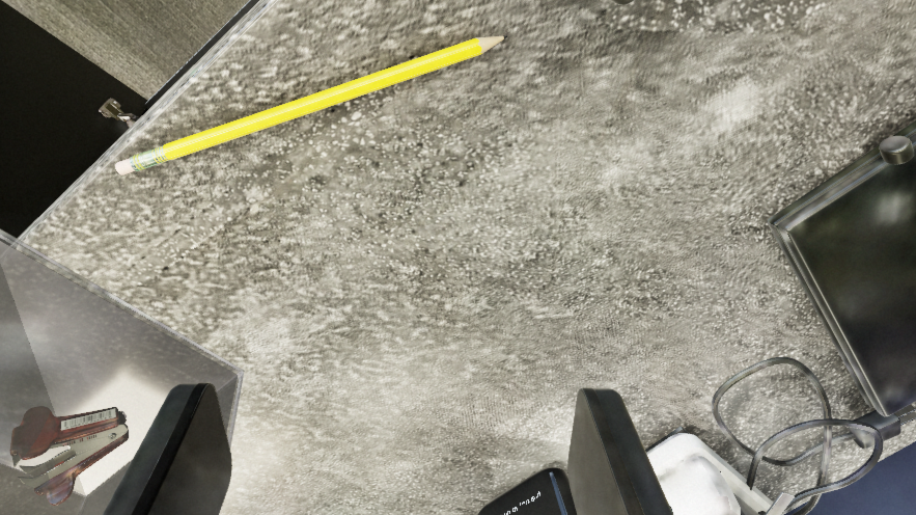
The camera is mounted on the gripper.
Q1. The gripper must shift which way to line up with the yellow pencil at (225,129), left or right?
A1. left

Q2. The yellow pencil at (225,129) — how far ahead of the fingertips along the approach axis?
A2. 16.8 cm

